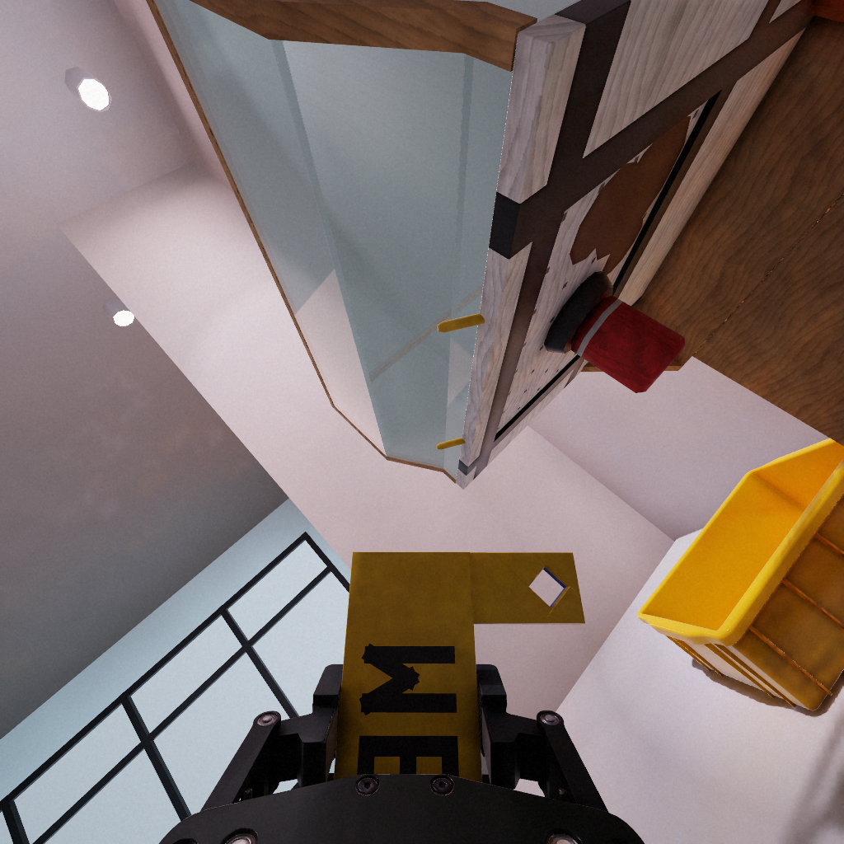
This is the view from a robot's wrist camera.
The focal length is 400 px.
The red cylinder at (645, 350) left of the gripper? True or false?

False

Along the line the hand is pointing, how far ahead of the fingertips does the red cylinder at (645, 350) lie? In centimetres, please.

Around 4 centimetres

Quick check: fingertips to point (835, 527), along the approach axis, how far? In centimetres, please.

Around 18 centimetres

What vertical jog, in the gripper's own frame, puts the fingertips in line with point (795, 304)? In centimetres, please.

18 centimetres up

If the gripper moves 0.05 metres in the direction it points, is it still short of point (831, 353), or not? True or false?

True

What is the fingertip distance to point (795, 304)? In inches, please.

Around 13 inches

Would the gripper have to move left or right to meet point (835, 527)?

Right

